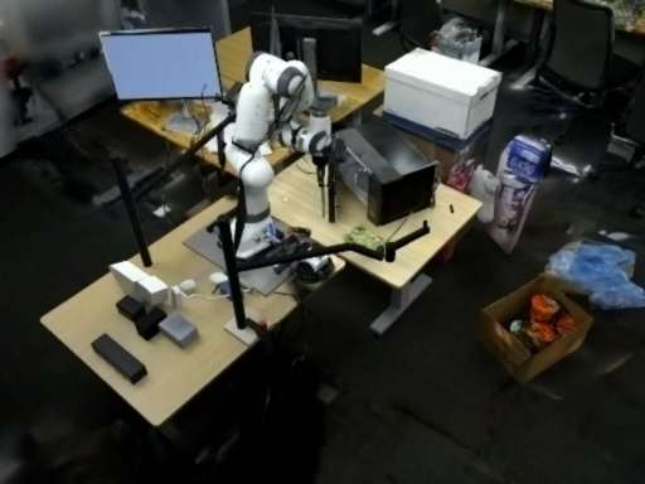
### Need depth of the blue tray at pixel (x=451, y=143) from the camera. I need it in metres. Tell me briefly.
Somewhere near 3.08 m.

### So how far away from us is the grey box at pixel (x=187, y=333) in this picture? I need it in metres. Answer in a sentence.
I'd estimate 2.05 m.

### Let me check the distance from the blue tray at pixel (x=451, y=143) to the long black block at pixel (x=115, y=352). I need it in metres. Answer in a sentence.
That's roughly 1.92 m.

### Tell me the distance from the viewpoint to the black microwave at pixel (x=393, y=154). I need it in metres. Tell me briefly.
Maybe 2.71 m.

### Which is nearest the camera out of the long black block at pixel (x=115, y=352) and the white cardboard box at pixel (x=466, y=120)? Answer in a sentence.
That would be the long black block.

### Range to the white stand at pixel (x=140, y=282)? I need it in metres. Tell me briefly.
Roughly 2.11 m from the viewpoint.

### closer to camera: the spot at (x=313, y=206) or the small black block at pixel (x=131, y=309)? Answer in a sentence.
The closer one is the small black block at pixel (x=131, y=309).

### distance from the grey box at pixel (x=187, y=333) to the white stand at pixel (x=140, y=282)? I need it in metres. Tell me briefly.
0.25 m

